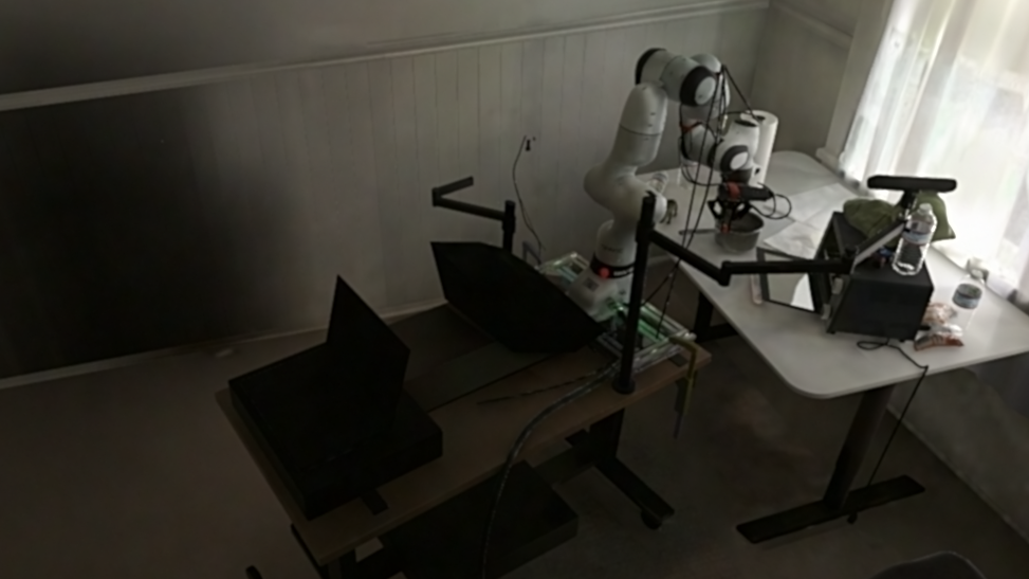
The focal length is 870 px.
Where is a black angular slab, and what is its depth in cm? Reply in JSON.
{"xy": [507, 303], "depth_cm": 235.9}
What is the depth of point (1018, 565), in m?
2.650
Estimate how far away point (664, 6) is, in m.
3.348
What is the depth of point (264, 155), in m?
3.267
